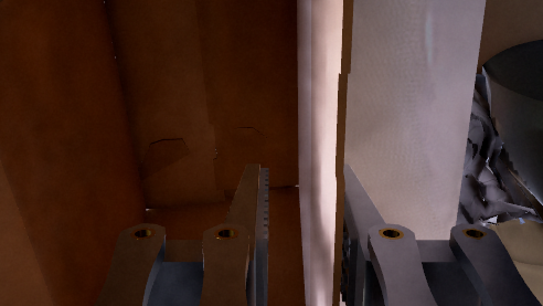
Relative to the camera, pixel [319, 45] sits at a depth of 13.4 cm.
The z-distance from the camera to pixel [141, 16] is 28.5 cm.
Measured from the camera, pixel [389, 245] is 13.0 cm away.
